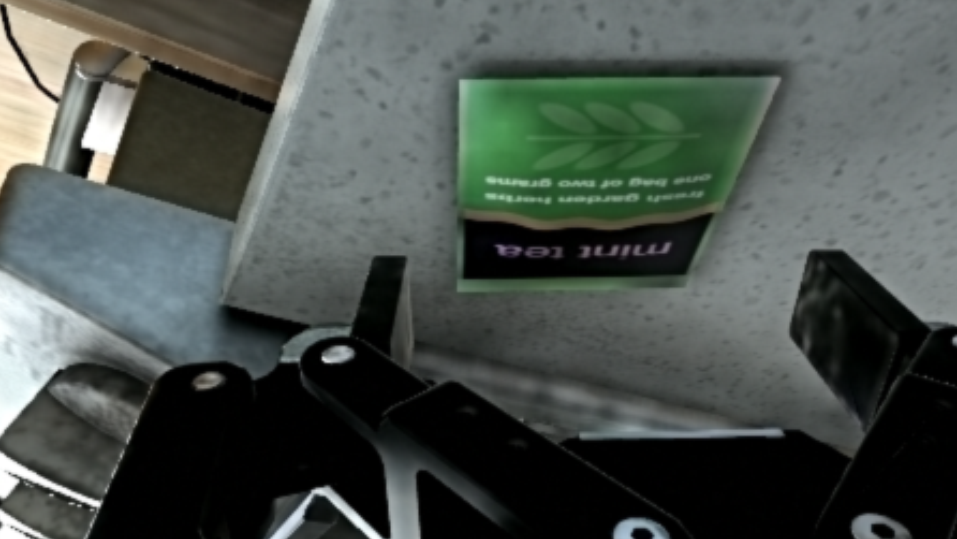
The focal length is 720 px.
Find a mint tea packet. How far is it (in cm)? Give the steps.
Position in the image: (666, 159)
Endpoints: (457, 184), (733, 184)
Apparent span = 733 - 457 = 276 px
Physical span: about 6.8 cm
Depth = focal length * physical span / apparent span = 720 * 6.8 / 276 = 17.7 cm
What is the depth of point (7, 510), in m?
0.271
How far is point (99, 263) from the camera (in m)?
0.217
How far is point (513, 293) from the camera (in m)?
0.221
